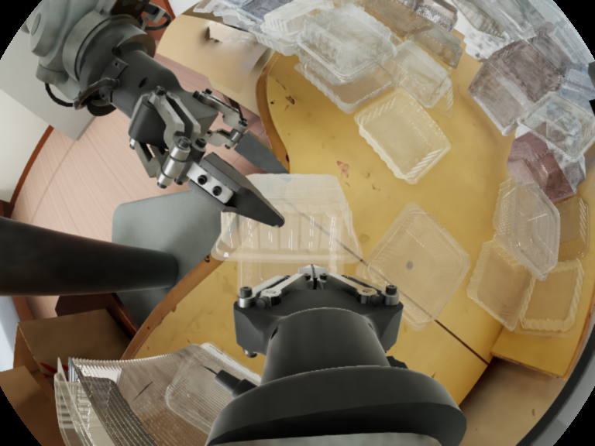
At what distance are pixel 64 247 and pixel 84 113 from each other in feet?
5.245

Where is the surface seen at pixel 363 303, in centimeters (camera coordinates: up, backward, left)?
(-4.3, -11.6, -3.5)

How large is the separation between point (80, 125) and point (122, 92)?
1.867m

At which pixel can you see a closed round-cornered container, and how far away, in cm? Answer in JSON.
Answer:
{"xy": [441, 267], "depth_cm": 19.0}

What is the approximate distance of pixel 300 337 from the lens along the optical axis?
7.2 cm

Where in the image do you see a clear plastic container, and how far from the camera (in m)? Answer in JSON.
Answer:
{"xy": [417, 150], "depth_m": 0.271}

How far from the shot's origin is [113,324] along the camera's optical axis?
0.533m

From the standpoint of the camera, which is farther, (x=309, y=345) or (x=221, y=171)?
(x=221, y=171)

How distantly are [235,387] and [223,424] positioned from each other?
0.033 m

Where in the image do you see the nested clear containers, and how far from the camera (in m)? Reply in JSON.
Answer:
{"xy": [346, 50], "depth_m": 0.210}

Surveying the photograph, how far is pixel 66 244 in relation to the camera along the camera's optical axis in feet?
0.926

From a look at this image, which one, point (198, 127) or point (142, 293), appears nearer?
point (198, 127)

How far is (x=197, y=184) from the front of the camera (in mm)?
118

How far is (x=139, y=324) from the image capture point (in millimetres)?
687

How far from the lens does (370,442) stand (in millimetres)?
23

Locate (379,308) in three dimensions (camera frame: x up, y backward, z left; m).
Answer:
(-0.045, -0.112, -0.043)

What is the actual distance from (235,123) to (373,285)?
0.170 meters

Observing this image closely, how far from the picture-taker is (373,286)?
0.414ft

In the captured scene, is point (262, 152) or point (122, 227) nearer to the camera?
point (262, 152)

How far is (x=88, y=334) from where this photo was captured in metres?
0.414
